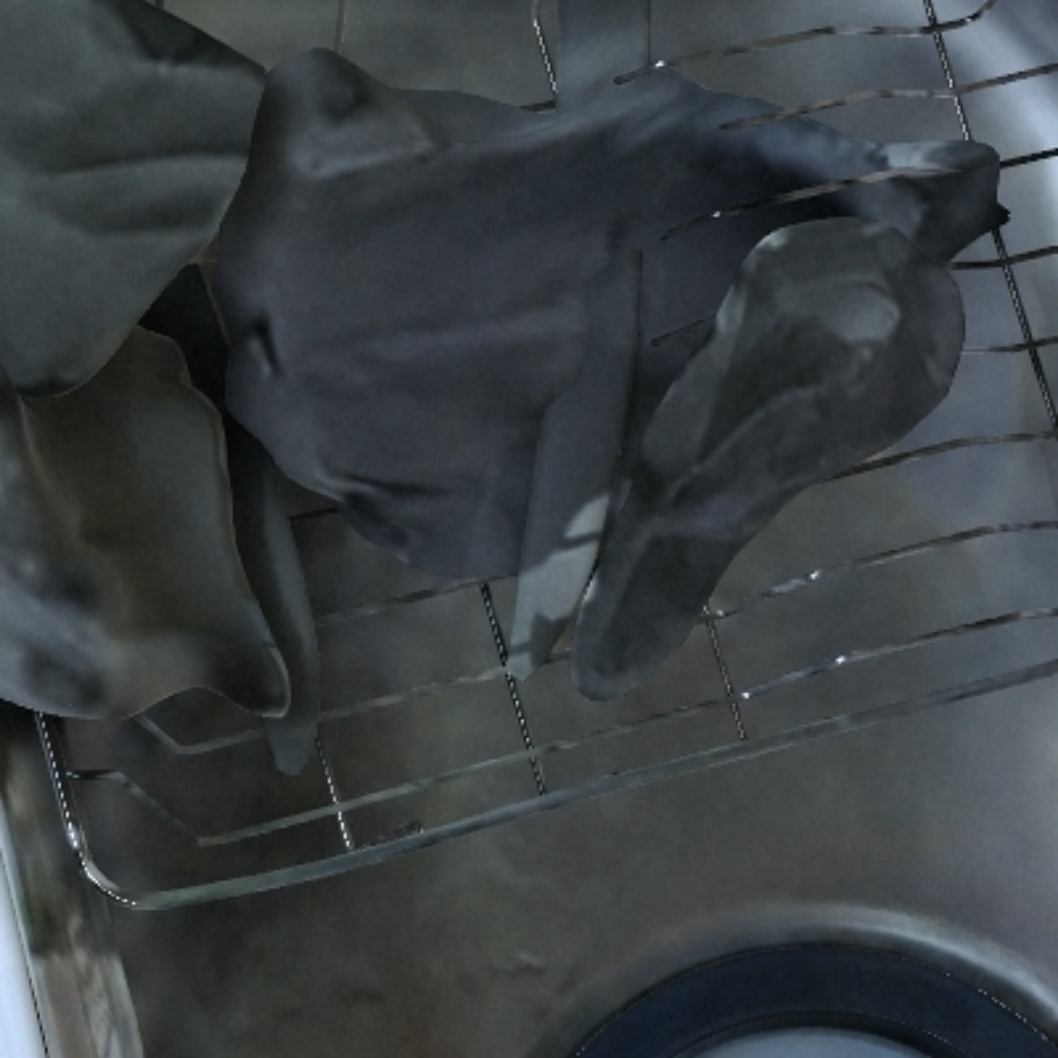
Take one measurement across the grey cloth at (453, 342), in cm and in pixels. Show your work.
Physical size ≈ 18.5 cm
Edges: (211, 285), (891, 446)
Apparent size = √((891 − 211)² + (446 − 285)²) = 699 px
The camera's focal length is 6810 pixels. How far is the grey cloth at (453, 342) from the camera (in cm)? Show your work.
Distance = focal length × physical size ÷ apparent size = 6810 × 18.5 ÷ 699 = 180.2 cm
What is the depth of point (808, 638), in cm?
192.2
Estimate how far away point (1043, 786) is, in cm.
191.3
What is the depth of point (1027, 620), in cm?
192.5
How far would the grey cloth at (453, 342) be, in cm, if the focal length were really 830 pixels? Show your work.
Distance = focal length × physical size ÷ apparent size = 830 × 18.5 ÷ 699 = 22.0 cm
